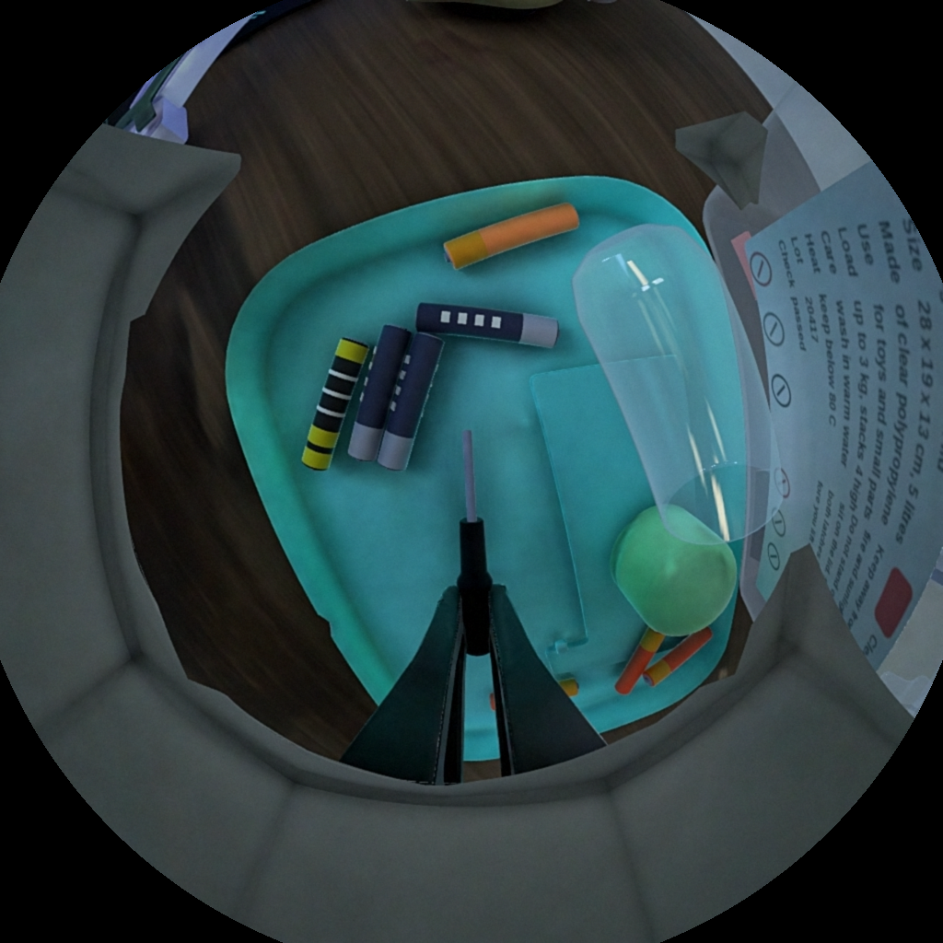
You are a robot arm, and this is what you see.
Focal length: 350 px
| lateral correction for the navy blue batteries at pixel (413, 391) | left 1.8 centimetres |
| required lateral move for the navy blue battery at pixel (364, 450) | left |
| closer to gripper tips (the orange battery at pixel (532, 230), the black yellow battery at pixel (342, 367)) | the black yellow battery |
| lens-to-navy blue battery at pixel (364, 450) distance | 10.6 centimetres |
| the navy blue batteries at pixel (413, 391) forward distance from tips along the tool axis | 3.3 centimetres |
